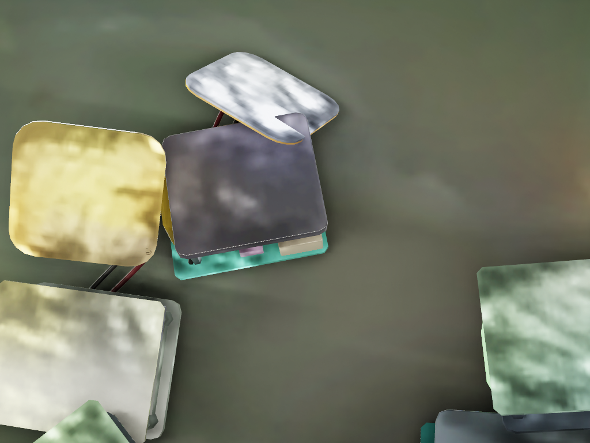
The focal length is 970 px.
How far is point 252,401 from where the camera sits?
27.7cm

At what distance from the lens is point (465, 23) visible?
1.047 feet

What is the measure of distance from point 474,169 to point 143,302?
11.0 centimetres

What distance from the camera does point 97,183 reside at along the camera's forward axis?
262 millimetres

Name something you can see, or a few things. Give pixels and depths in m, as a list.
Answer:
- yellow square slab [108, 187]: 0.263 m

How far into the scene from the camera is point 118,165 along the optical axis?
0.855ft

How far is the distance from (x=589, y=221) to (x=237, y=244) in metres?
0.105

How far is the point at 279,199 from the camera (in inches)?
10.94

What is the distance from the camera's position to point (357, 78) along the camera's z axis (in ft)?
1.031

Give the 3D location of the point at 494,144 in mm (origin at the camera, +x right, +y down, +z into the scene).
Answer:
(62, -24, 302)

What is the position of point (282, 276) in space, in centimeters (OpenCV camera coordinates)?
(-0.4, 1.6, 29.1)

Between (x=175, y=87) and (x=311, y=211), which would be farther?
(x=175, y=87)

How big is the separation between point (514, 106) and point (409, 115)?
3.3 centimetres

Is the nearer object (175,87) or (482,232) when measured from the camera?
(482,232)

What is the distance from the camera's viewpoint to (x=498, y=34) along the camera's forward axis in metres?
0.317

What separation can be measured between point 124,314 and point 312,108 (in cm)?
8.8

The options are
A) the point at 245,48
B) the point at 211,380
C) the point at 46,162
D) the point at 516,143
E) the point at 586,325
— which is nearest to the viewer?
the point at 586,325

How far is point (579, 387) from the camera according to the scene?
232mm
